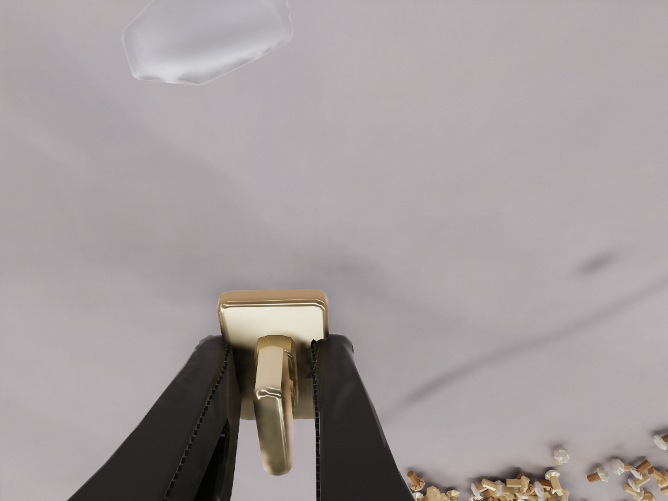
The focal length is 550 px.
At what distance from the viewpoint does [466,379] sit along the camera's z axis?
0.135m

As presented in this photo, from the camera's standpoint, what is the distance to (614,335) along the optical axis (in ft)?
0.420

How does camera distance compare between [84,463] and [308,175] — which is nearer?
[308,175]

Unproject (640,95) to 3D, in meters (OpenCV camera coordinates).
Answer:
(0.052, -0.026, 0.093)

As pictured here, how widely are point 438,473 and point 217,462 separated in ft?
0.306

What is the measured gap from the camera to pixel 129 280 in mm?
112

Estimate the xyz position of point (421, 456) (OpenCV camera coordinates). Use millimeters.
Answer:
(25, 58, 153)

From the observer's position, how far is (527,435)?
14.9 cm

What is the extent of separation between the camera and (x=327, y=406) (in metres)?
0.072

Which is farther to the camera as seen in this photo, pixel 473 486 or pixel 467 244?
pixel 473 486

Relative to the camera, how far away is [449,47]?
0.087 meters

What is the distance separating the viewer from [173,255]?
10.8cm

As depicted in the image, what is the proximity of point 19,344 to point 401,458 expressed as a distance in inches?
3.98

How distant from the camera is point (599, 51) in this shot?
89 millimetres

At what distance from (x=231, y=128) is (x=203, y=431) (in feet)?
0.163

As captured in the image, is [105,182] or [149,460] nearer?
[149,460]
